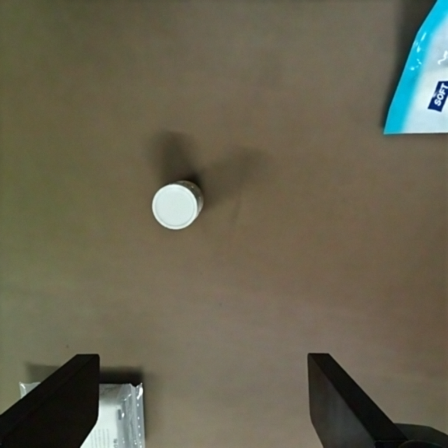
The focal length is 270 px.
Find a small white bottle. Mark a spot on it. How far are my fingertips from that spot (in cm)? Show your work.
Where the fingertips would meet: at (204, 375), depth ≈ 9.1 cm
Small white bottle: at (172, 202), depth ≈ 18.9 cm
Forward = object depth - fingertip depth = 18.9 - 9.1 = 9.8 cm
Right of the fingertips ≈ -3.0 cm
Down from the fingertips ≈ -6.8 cm
Distance = √(forward² + right² + down²) = √(9.8² + (-3.0)² + (-6.8)²) = 12.3 cm
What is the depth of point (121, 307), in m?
0.26
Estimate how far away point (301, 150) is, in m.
0.23
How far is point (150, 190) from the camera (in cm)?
23.5
